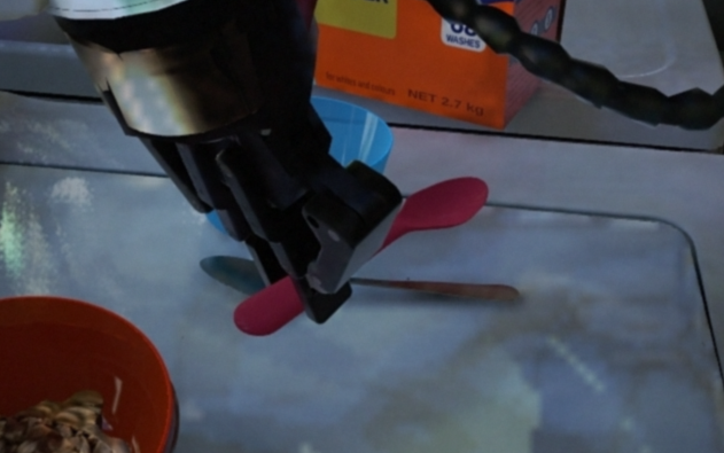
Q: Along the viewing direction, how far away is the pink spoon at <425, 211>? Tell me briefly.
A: About 18.7 inches.
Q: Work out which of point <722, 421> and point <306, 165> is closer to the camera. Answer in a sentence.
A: I'd say point <306, 165>.
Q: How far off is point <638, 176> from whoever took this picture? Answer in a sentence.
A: It's roughly 24.0 inches from the lens.
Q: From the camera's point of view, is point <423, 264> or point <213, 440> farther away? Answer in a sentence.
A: Point <423, 264> is further away.
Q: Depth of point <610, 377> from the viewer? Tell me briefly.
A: Close to 17.8 inches.
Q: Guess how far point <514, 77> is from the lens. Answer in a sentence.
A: The depth is 25.5 inches.
